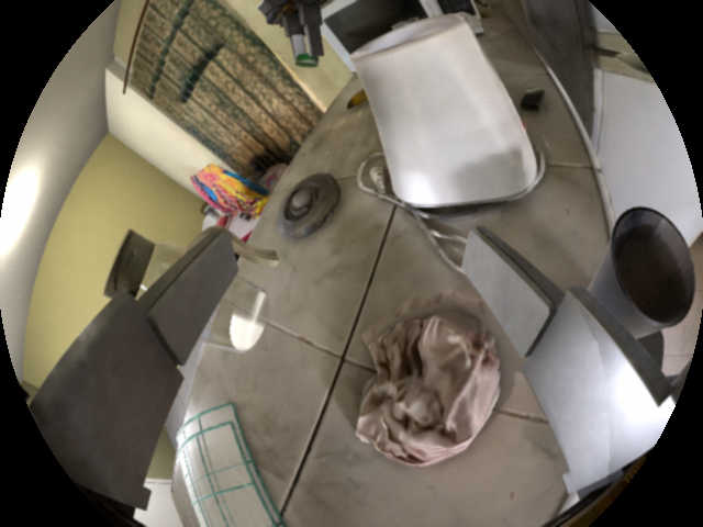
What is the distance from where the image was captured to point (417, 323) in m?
0.214

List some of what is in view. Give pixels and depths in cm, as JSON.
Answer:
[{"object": "crumpled rag", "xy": [398, 415], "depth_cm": 16.6}, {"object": "turquoise grid panel", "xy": [210, 451], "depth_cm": 23.3}, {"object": "small black block", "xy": [533, 104], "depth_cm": 22.5}, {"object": "dark lid", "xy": [294, 222], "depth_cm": 38.0}, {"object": "metallic cup", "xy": [623, 277], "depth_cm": 9.5}]

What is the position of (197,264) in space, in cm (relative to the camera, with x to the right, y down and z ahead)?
(-4.4, 0.0, 6.1)

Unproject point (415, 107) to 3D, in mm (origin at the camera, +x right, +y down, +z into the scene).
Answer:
(52, -126, 163)

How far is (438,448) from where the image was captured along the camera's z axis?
0.133 m

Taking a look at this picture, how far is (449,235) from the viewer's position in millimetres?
232

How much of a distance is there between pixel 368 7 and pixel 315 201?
61.3cm

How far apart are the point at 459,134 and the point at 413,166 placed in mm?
58

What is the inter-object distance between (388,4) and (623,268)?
75.9cm

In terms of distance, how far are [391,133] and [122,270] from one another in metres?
0.304

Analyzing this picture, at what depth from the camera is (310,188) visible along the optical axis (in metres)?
0.407

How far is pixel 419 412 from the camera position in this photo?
149mm

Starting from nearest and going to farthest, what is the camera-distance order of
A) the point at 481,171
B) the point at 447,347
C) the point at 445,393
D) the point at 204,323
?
the point at 204,323
the point at 445,393
the point at 447,347
the point at 481,171

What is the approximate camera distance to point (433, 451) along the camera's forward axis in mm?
134

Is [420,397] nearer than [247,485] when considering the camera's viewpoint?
Yes

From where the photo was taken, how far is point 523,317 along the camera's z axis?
5.3 centimetres

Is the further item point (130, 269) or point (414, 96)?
point (130, 269)

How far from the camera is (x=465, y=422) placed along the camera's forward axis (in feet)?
0.413
